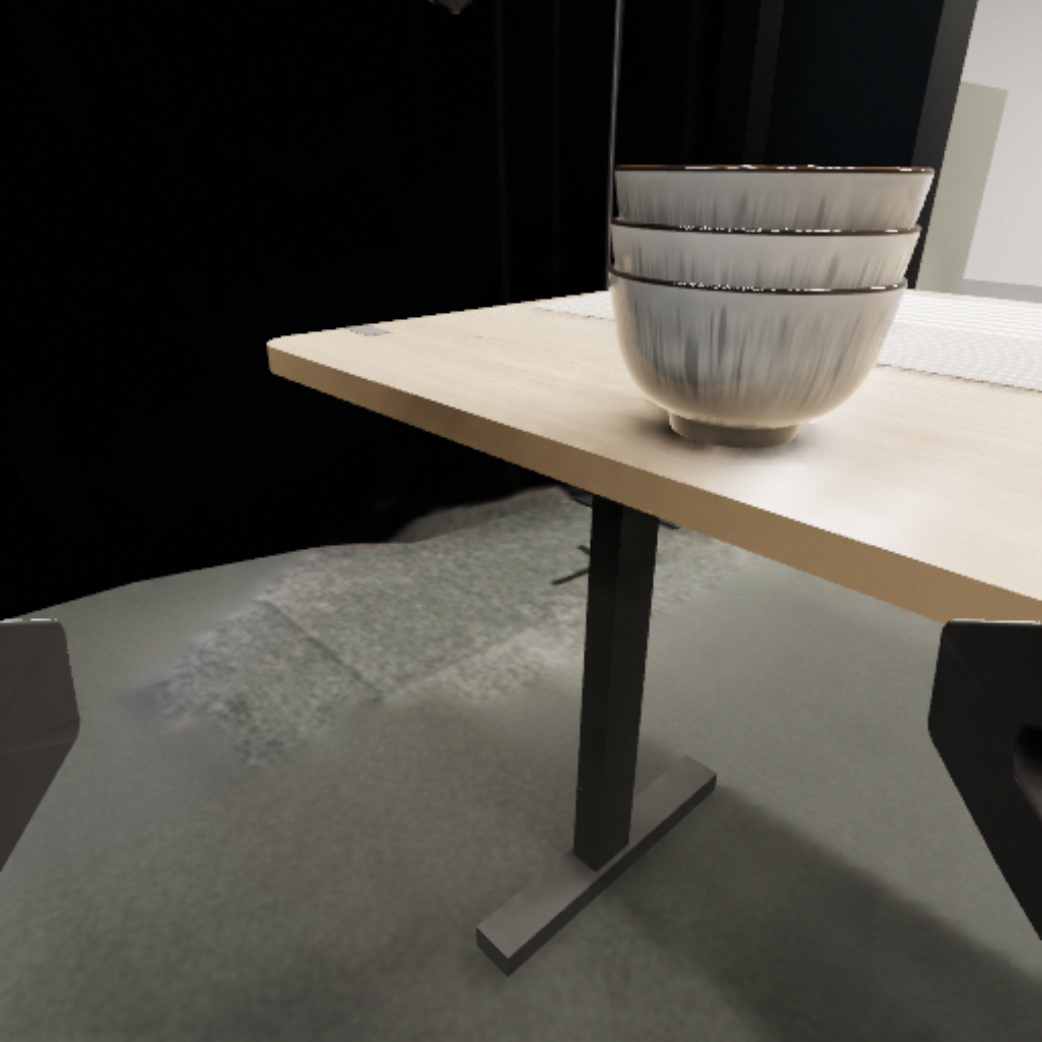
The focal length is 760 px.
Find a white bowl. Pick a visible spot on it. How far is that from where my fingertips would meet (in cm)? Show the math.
Where the fingertips would meet: at (503, 675), depth ≈ 8.8 cm
White bowl: at (699, 196), depth ≈ 25.6 cm
Ahead = object depth - fingertip depth = 25.6 - 8.8 = 16.8 cm
Right of the fingertips ≈ 6.2 cm
Down from the fingertips ≈ -12.7 cm
Straight-line distance = √(ahead² + right² + down²) = √(16.8² + 6.2² + (-12.7)²) = 22.0 cm
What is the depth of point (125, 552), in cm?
150.7
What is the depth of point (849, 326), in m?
0.267
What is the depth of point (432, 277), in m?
1.548
